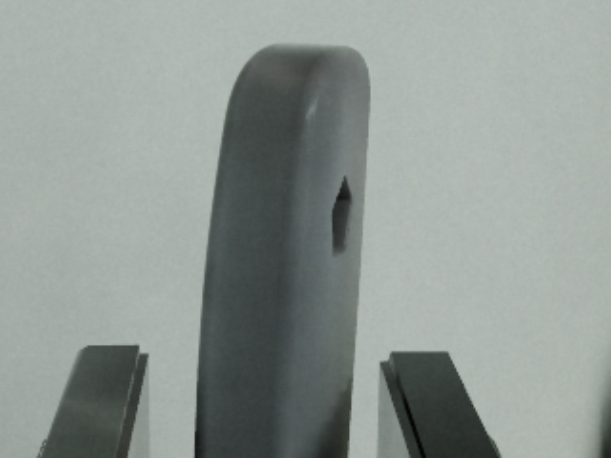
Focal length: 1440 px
What depth would a depth sensor at the camera report for point (x=316, y=193)? About 0.117 meters.
does point (x=281, y=216) sit further than 0.08 meters away from the lens Yes.
Give the depth of point (x=344, y=6) relative to the camera. About 0.284 meters.
Point (x=117, y=357) or point (x=419, y=239), farther from camera? Point (x=419, y=239).
quick check: point (x=354, y=20) or point (x=230, y=109) closer to cam? Point (x=230, y=109).
